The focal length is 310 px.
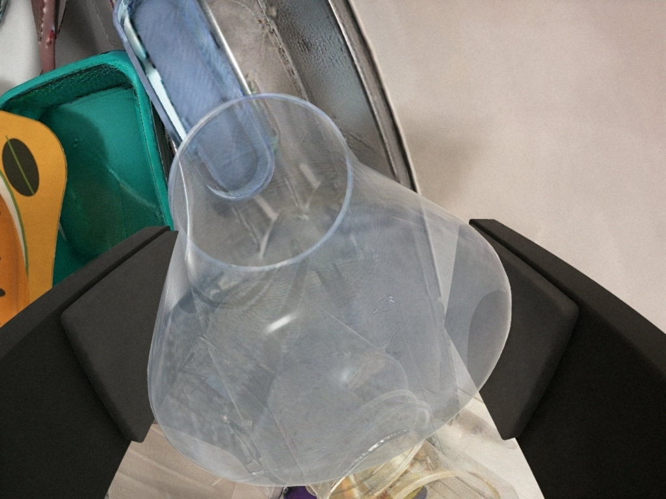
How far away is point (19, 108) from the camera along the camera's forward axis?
0.101 metres

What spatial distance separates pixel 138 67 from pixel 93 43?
148 millimetres

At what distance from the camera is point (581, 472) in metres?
0.023

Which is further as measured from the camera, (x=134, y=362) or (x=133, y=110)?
(x=133, y=110)

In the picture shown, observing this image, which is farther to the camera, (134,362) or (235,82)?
(235,82)

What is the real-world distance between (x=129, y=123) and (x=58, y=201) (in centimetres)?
7.6

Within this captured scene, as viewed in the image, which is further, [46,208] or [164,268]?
[46,208]

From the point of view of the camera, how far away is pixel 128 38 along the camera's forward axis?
11.6cm

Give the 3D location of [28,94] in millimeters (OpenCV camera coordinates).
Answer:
(-167, -85, 96)

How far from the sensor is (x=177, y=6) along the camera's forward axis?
124 mm

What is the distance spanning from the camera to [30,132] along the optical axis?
0.101 metres

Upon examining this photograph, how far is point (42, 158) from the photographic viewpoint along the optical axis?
111 millimetres

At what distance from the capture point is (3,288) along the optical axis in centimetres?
11.2

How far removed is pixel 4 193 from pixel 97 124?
80 mm

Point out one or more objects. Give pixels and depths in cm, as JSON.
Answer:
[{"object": "translucent plastic container", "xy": [285, 248], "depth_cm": 2.6}, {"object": "reddish utensil", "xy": [46, 56], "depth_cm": 11.5}]

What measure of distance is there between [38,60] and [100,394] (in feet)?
0.803

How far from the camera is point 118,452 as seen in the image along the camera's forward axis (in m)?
0.035

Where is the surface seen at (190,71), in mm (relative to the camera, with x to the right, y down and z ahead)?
(-82, -103, 145)
